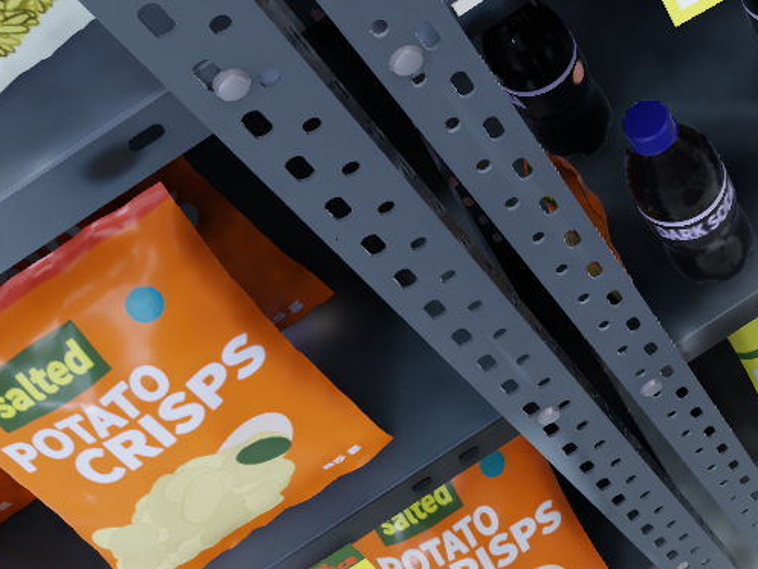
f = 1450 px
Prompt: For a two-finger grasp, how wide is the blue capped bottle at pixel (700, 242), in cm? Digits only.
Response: 5.4

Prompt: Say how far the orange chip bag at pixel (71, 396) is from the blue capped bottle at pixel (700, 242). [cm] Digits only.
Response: 36.4

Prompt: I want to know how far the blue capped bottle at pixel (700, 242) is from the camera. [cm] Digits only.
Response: 85.3

